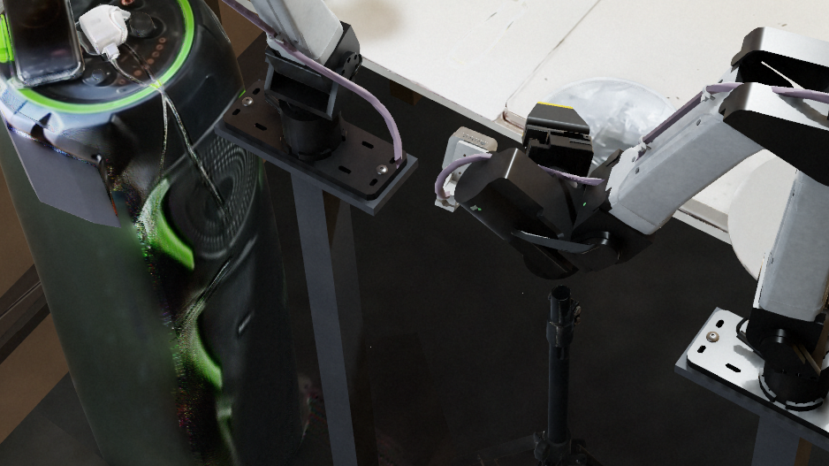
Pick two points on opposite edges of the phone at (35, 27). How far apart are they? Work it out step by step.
Actual span: about 7.3 cm
Edges: (9, 34), (74, 19)
Span in the image = sqrt((74 - 9)^2 + (34 - 19)^2) = 67 px
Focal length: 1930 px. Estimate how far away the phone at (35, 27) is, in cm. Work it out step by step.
Distance = focal length * actual span / span in the image = 1930 * 7.3 / 67 = 210.3 cm
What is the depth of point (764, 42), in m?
1.505
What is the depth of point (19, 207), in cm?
231.2
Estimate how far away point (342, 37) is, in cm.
191.0
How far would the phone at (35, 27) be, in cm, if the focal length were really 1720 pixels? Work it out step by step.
Distance = focal length * actual span / span in the image = 1720 * 7.3 / 67 = 187.4 cm
